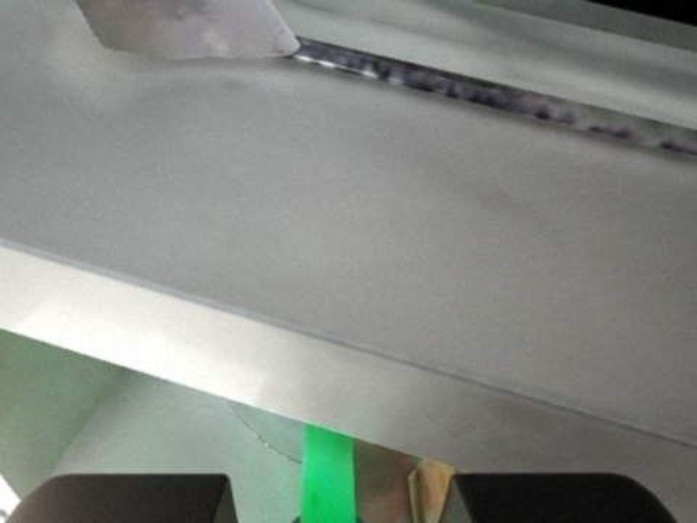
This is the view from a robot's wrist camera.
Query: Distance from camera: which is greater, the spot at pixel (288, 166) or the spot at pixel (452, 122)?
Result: spot at pixel (452, 122)
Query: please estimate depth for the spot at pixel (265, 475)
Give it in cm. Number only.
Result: 26.2
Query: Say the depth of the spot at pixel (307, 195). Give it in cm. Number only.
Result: 12.8
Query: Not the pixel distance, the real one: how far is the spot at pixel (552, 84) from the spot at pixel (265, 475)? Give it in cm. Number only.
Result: 28.5
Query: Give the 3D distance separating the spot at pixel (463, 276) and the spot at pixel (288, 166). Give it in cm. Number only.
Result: 6.4
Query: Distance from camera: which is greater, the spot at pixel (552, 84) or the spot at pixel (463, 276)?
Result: spot at pixel (552, 84)
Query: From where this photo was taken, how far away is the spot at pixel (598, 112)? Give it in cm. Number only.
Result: 20.3
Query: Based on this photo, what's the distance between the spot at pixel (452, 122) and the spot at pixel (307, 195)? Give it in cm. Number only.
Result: 9.3
